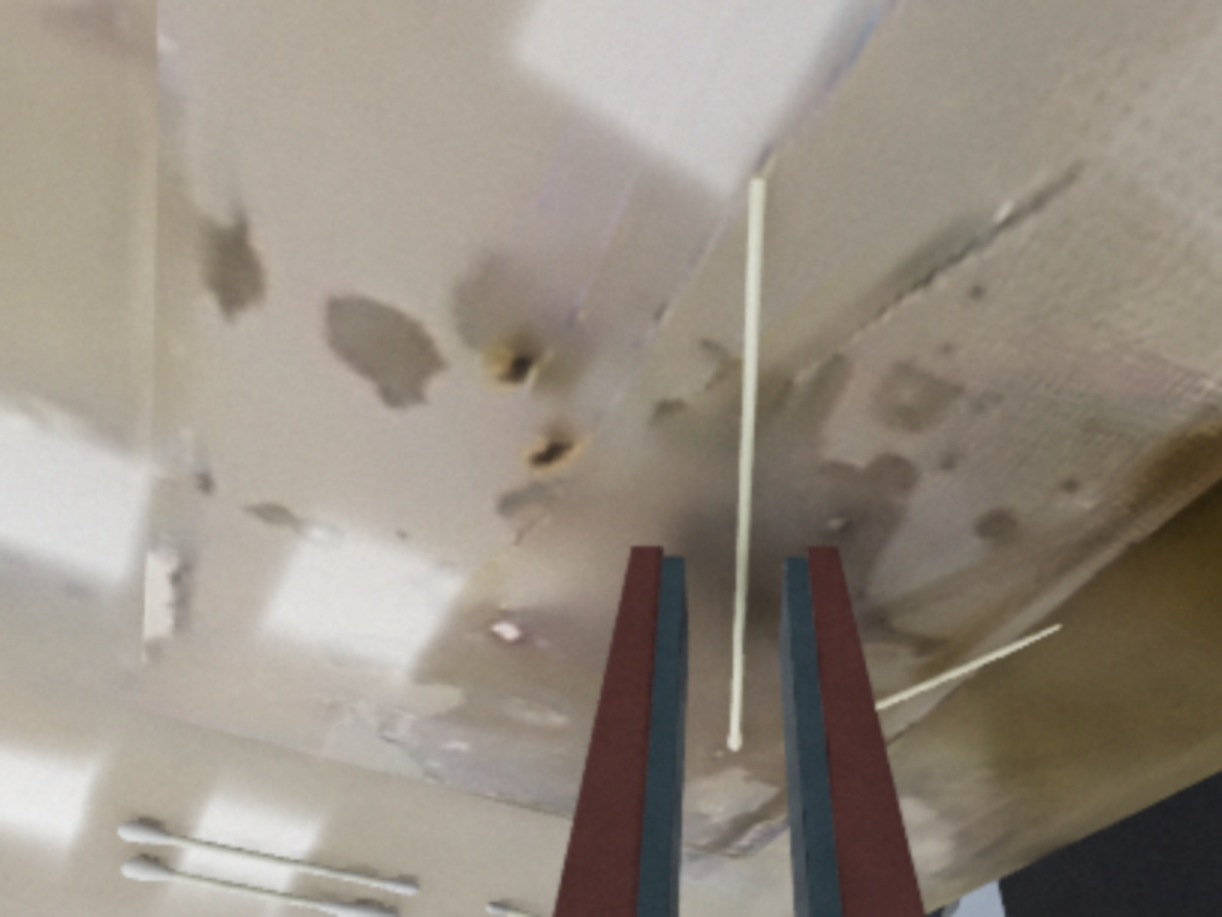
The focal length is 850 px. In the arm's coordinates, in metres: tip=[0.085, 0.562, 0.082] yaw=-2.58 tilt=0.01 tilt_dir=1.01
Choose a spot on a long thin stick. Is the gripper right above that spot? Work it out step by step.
Long thin stick: pixel (749, 345)
Spot straight below the gripper: (734, 541)
Gap right in the picture ≈ 0.002 m
Gap up in the picture ≈ 0.037 m
Picture right, in the arm's axes = (cos(yaw), sin(yaw)) = (cos(-2.58), sin(-2.58)) = (-0.846, -0.533)
Picture up, in the arm's axes = (-sin(yaw), cos(yaw)) = (0.533, -0.846)
Move = gap right × picture right + gap up × picture up = 0.002 × (-0.846, -0.533) + 0.037 × (0.533, -0.846) = (0.018, -0.032) m
Target = tip + move = (0.085, 0.562) + (0.018, -0.032) = (0.103, 0.530) m
Distance to move = √(0.018² + (-0.032)²) = 0.037 m
Lined up (within 0.02 m)? 0.037 ≥ 0.02, so no
